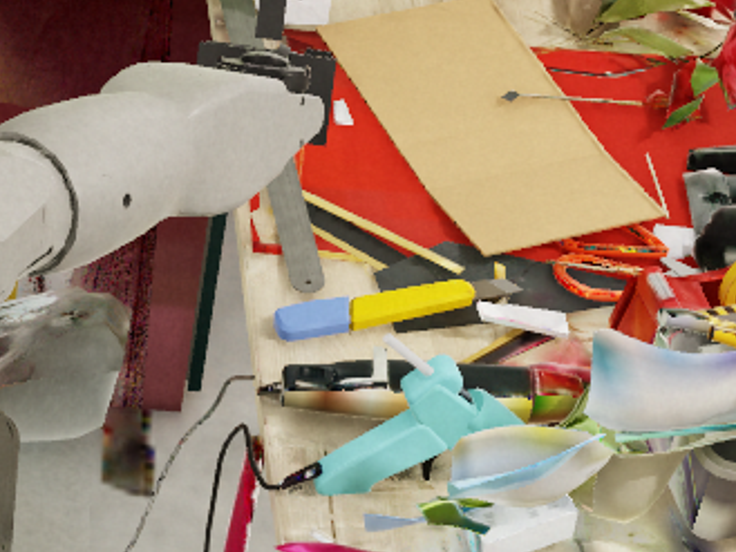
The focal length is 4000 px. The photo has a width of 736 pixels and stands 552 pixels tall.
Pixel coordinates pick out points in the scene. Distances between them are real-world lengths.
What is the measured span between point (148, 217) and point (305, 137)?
214 mm

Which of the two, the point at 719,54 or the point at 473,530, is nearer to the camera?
the point at 473,530

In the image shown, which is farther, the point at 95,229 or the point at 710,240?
the point at 710,240

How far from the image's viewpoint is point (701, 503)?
2968mm

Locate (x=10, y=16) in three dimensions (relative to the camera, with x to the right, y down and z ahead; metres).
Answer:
(-0.332, -0.240, 3.720)

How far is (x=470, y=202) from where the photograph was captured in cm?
323.9

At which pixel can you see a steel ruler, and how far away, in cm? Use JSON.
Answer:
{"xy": [300, 229], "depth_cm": 319.4}

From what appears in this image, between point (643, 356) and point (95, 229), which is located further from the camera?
point (643, 356)

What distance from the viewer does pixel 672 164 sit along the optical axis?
10.896 feet

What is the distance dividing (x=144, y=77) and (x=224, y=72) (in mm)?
66

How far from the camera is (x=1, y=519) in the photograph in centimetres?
363.2

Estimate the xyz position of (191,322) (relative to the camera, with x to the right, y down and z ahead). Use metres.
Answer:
(-0.177, 0.047, 4.007)

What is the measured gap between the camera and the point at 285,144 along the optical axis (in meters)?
2.783

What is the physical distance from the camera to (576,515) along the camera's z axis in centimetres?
294.8

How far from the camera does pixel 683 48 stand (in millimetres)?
3368

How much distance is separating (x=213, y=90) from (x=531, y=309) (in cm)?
52.2

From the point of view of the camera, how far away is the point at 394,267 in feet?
10.425

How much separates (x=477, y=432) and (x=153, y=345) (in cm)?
121.5
